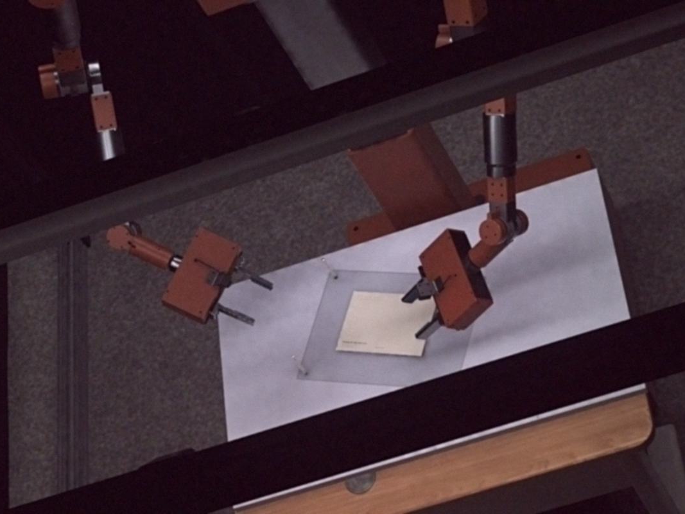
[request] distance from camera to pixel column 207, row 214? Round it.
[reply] Approx. 5.7 m
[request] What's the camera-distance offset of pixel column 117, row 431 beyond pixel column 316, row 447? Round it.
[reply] Approx. 2.8 m
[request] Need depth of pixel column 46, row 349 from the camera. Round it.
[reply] Approx. 5.7 m
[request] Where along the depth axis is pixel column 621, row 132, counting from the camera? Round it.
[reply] Approx. 5.4 m
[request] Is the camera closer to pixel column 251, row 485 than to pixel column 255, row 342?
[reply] Yes
